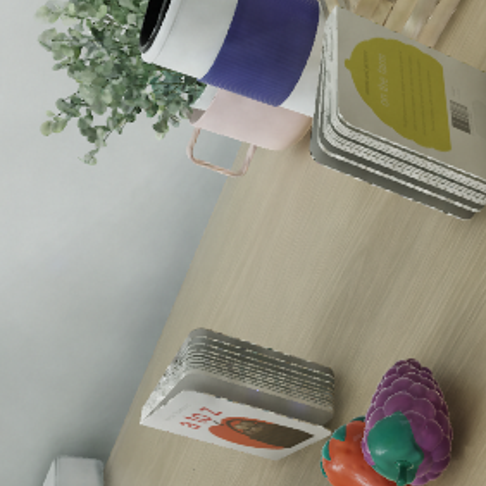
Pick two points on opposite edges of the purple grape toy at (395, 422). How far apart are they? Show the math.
Physical span: about 4.0 cm
Endpoints: (365, 422), (449, 422)
Span in the image = 449 - 365 = 84 px
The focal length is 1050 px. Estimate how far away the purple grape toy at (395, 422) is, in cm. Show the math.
Distance = focal length * physical span / span in the image = 1050 * 4.0 / 84 = 50.0 cm
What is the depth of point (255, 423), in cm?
65.8
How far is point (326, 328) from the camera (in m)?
0.714
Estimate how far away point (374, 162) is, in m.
0.533
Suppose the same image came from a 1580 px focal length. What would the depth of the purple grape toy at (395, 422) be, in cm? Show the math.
Distance = focal length * physical span / span in the image = 1580 * 4.0 / 84 = 75.2 cm
